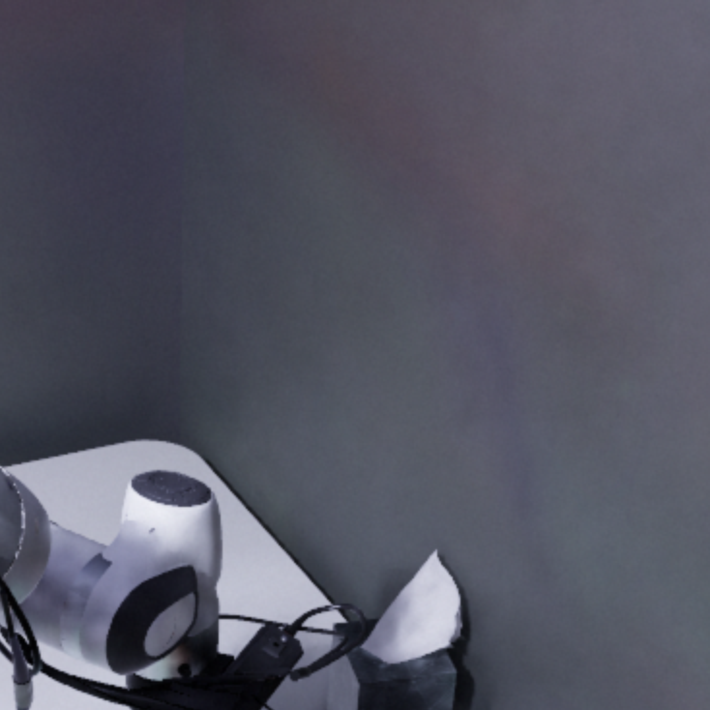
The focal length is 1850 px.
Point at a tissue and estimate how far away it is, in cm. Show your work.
Location: (413, 612)
Edges: (394, 663), (456, 585)
Size in the image = √((456 − 394)² + (663 − 585)²) = 100 px
Physical size ≈ 10.9 cm
Distance = focal length × physical size / size in the image = 1850 × 10.9 / 100 = 201.7 cm
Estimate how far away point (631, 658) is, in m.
1.770
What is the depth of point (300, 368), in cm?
226.7
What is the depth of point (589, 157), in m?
1.646
